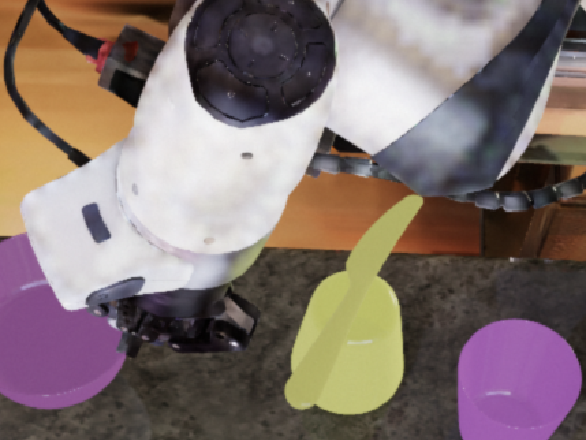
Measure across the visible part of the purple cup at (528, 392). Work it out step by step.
Physical span: about 7.5 cm
Opposite edges: (457, 392), (578, 392)
Span in pixels = 578 - 457 = 121 px
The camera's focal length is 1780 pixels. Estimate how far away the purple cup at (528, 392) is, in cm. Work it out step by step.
Distance = focal length * physical span / span in pixels = 1780 * 7.5 / 121 = 110.3 cm
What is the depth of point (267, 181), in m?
0.83
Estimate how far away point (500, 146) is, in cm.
86.1
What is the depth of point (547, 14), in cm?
84.8
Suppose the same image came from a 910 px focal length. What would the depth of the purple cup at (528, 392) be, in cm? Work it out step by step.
Distance = focal length * physical span / span in pixels = 910 * 7.5 / 121 = 56.4 cm
